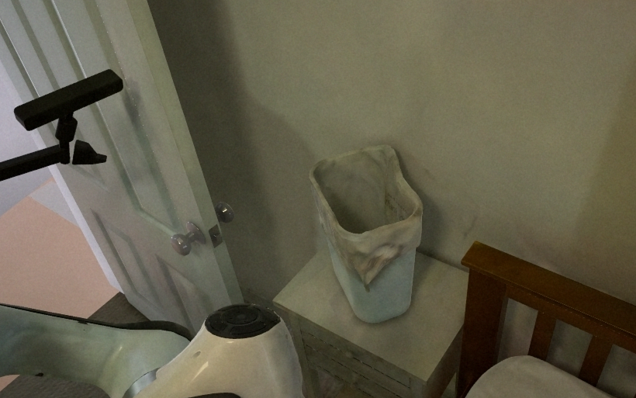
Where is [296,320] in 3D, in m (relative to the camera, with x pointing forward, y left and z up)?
(1.377, 0.050, -0.285)

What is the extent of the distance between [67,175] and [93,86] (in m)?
0.936

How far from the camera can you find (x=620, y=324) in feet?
3.112

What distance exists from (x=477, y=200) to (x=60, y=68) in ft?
3.143

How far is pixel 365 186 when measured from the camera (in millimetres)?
1302

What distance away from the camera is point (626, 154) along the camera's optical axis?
3.051 ft

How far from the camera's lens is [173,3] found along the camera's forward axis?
143.9cm

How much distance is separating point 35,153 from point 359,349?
727 mm

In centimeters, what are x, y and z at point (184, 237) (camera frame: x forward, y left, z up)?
(128.3, 28.9, -8.3)

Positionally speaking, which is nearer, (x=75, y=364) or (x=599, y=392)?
(x=75, y=364)

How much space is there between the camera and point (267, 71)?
1.371 meters

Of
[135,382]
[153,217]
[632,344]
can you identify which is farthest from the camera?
[153,217]

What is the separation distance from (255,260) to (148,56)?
1097mm

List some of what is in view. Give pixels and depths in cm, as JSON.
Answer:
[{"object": "bag lined bin", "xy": [378, 219], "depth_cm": 133.9}]

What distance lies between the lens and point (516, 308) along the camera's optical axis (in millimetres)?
1322

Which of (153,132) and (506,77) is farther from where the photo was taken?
(153,132)

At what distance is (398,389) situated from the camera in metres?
1.282

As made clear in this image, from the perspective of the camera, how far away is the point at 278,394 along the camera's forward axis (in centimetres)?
55.4
